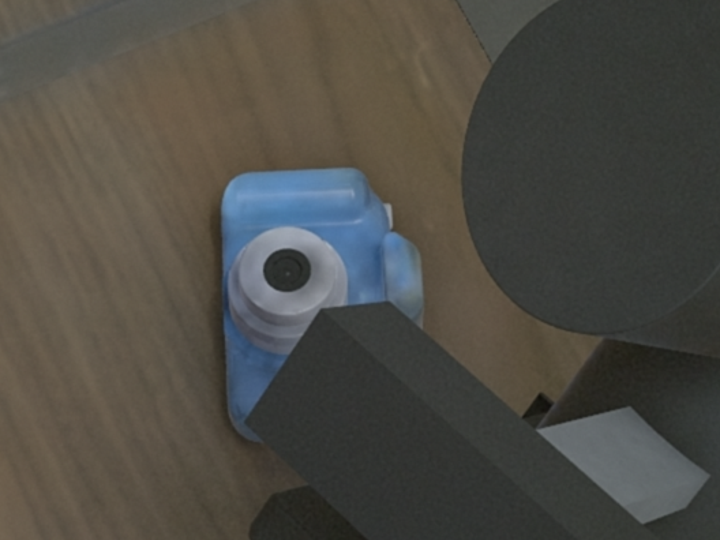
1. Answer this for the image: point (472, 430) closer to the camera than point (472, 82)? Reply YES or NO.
YES
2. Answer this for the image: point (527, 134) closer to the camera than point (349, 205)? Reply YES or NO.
YES
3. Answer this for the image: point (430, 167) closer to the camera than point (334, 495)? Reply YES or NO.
NO
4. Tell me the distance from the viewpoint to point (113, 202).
Roughly 71.8 cm
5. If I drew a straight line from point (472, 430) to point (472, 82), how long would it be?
Roughly 37.6 cm
